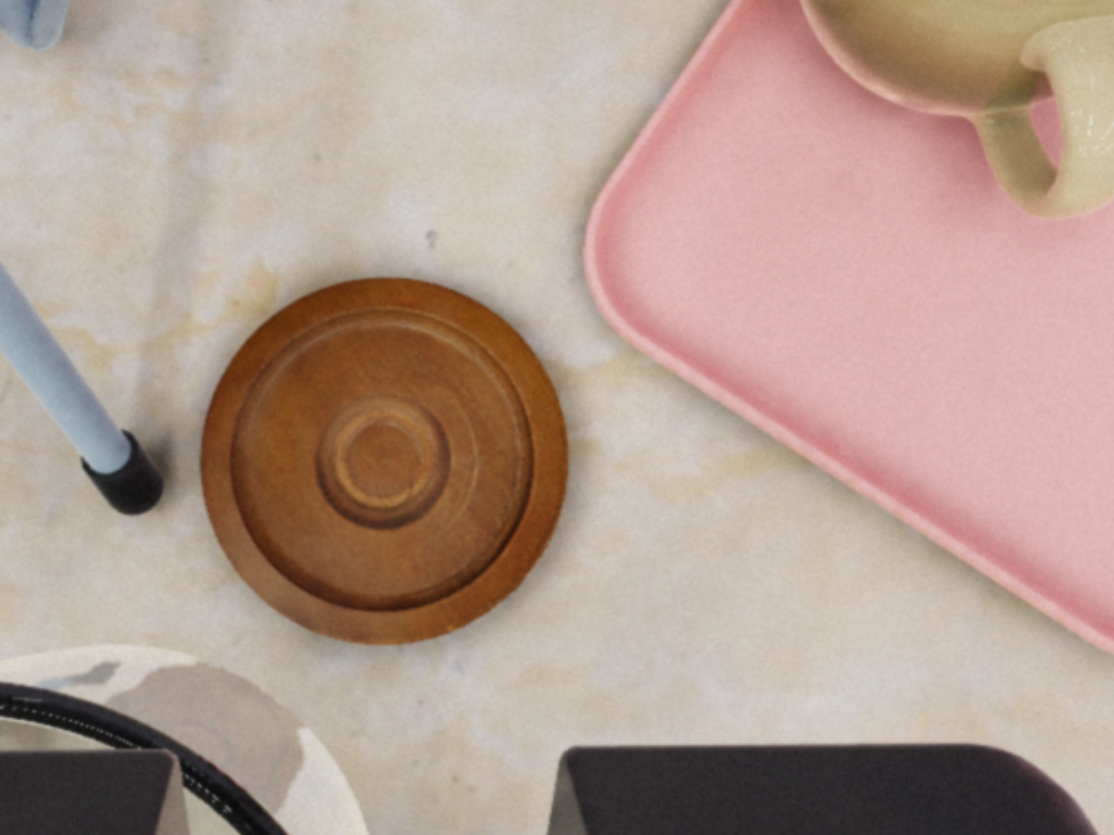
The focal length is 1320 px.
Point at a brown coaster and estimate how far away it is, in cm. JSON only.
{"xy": [383, 392], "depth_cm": 40.0}
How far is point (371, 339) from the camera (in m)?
0.401
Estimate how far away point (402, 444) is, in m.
0.401
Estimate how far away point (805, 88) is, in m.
0.402
